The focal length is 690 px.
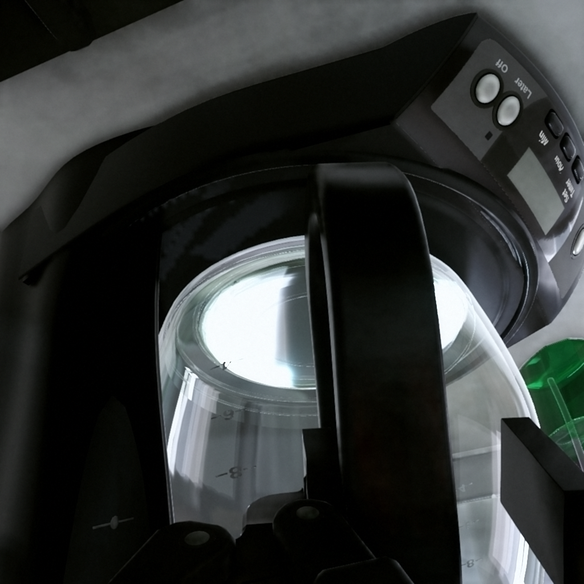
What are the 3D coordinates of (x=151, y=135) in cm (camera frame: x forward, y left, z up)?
(25.1, 5.1, 5.7)

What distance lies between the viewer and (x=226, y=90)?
25.3 centimetres

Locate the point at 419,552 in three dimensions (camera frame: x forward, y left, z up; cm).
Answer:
(12.5, -2.3, -4.7)

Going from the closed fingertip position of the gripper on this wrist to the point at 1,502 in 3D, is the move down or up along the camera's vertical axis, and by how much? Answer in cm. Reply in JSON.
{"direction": "down", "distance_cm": 2.5}

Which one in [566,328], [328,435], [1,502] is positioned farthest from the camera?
[566,328]

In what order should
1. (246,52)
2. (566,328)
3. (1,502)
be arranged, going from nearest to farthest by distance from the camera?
(1,502) < (246,52) < (566,328)

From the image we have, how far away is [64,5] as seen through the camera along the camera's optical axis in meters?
0.190

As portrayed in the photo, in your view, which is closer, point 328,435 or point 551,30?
point 328,435

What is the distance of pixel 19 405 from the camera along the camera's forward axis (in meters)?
0.233

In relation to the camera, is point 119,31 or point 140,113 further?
point 140,113

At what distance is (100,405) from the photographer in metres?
0.208

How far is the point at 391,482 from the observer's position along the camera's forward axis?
0.127 metres

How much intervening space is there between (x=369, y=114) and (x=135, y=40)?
8.5 cm

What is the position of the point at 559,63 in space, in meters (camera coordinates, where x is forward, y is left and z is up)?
(0.252, -0.098, 0.083)

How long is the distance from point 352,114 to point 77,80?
10.1cm

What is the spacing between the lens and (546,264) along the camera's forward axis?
28.4 cm

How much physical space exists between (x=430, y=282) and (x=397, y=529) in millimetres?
47

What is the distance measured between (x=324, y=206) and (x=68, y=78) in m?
0.142

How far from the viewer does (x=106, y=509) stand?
0.183 metres

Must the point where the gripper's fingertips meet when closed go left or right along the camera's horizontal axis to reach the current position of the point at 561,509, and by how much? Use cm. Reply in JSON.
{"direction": "right", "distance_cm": 2.0}

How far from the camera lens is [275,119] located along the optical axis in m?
0.228

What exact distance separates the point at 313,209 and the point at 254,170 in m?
0.056

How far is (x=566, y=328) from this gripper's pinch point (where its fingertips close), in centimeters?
26.8

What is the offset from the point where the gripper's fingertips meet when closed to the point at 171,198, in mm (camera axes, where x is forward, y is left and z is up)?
(66, 70, 71)

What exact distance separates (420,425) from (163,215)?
0.461 ft

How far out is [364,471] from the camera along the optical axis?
0.416 feet
